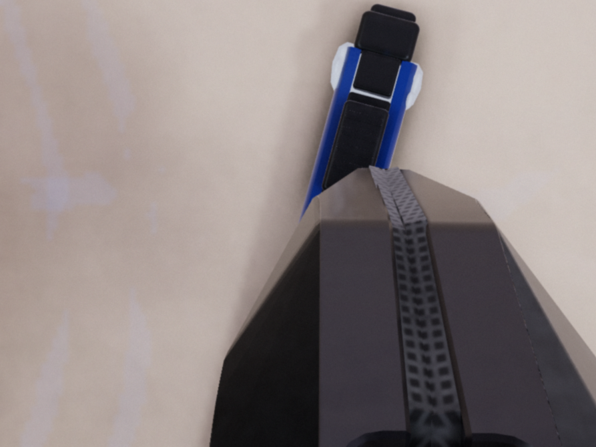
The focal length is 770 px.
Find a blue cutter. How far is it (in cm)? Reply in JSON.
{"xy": [383, 59], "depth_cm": 14.2}
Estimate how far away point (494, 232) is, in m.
0.07
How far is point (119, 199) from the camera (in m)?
0.15
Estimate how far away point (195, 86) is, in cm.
15.1
